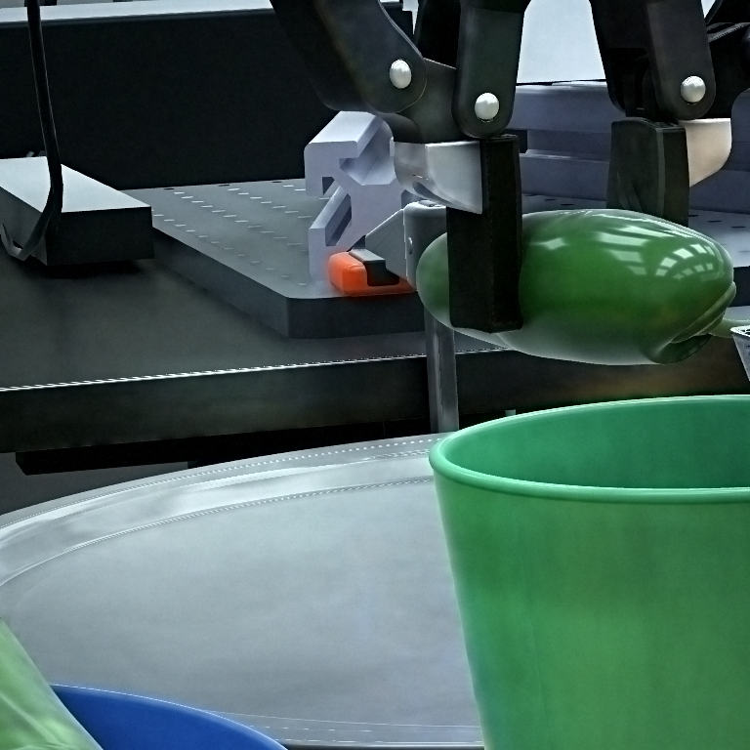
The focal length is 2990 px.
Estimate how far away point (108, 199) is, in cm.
117.3
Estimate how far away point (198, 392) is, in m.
0.864
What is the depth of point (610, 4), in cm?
59.6
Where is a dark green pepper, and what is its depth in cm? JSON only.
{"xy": [671, 290], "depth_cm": 54.7}
